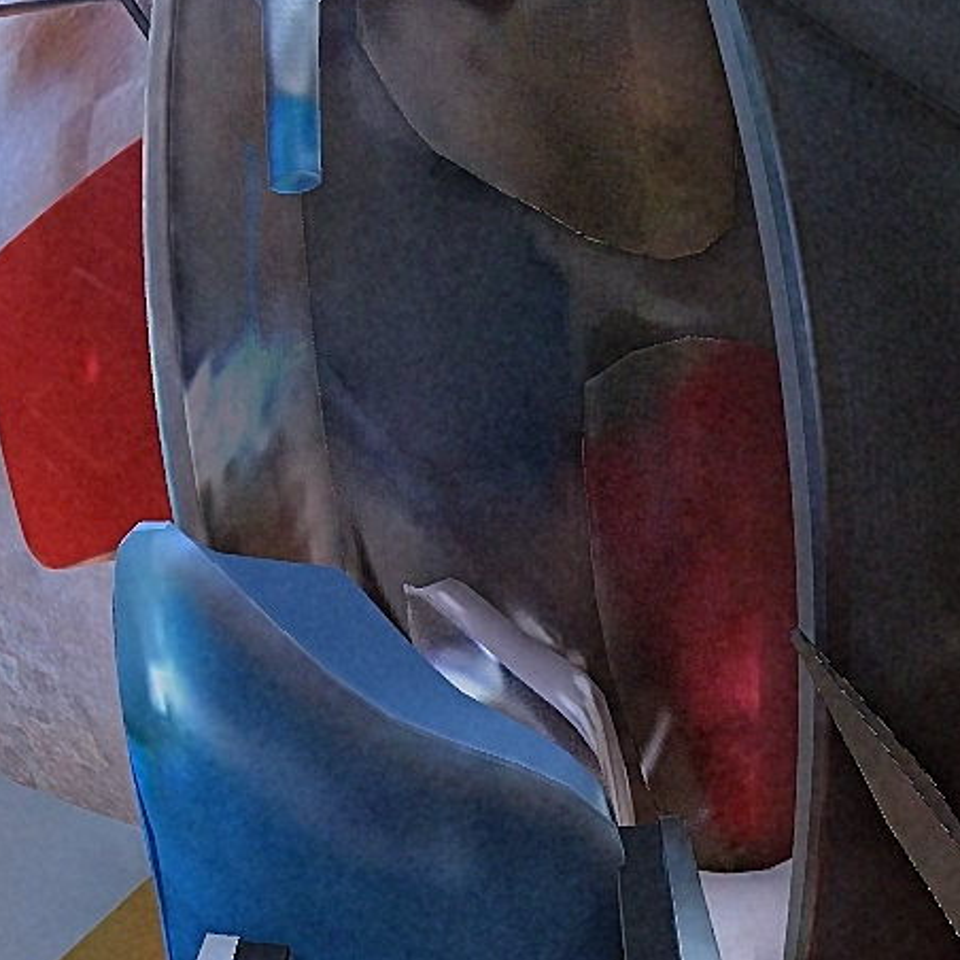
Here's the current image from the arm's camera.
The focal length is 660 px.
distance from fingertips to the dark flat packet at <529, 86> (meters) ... 0.222
